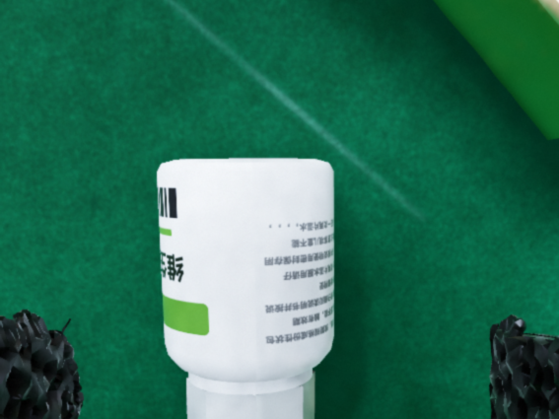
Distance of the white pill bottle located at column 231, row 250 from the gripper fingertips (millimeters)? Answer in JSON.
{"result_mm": 25}
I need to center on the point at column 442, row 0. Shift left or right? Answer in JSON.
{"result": "right"}
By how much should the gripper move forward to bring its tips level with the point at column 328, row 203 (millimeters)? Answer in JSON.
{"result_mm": 31}
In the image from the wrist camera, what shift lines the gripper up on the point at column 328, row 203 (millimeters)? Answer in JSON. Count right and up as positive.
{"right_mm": 8, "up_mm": 19}
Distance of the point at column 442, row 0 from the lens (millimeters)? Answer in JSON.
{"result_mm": 134}
